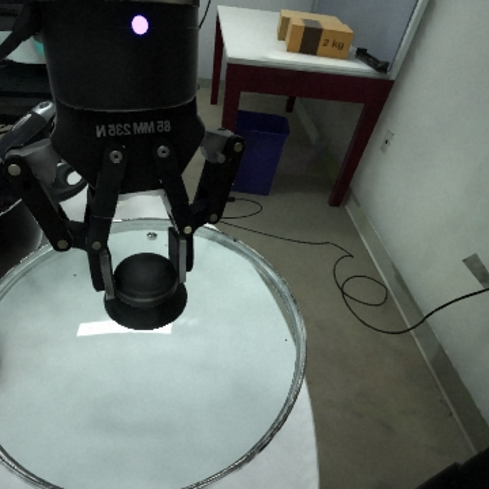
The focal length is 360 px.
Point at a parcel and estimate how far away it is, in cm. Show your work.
Location: (298, 31)
Edges: (286, 33), (351, 43)
Span in pixels = sqrt((351 - 286)^2 + (43 - 33)^2) = 66 px
Real span ≈ 31.2 cm
Depth = focal length * real span / span in pixels = 360 * 31.2 / 66 = 170.2 cm
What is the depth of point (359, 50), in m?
1.753
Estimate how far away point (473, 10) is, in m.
1.233
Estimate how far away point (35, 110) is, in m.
0.533
